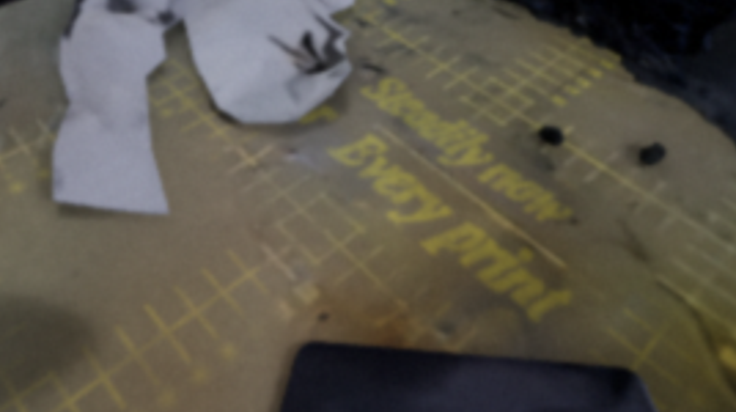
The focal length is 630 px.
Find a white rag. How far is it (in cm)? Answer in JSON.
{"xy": [243, 4], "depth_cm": 29.1}
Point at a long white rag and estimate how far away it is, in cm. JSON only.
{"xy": [100, 113], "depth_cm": 24.6}
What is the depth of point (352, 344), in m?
0.183
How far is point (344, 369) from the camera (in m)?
0.178
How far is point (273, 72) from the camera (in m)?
0.265
